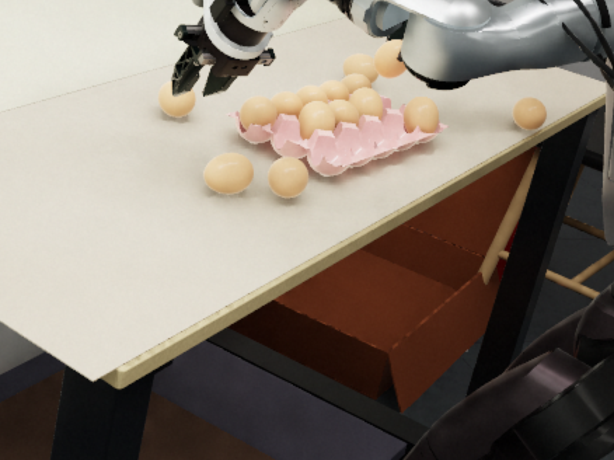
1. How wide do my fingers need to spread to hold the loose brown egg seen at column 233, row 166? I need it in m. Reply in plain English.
Approximately 0.05 metres.
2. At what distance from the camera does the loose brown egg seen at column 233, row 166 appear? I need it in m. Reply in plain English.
Roughly 1.20 metres from the viewpoint.
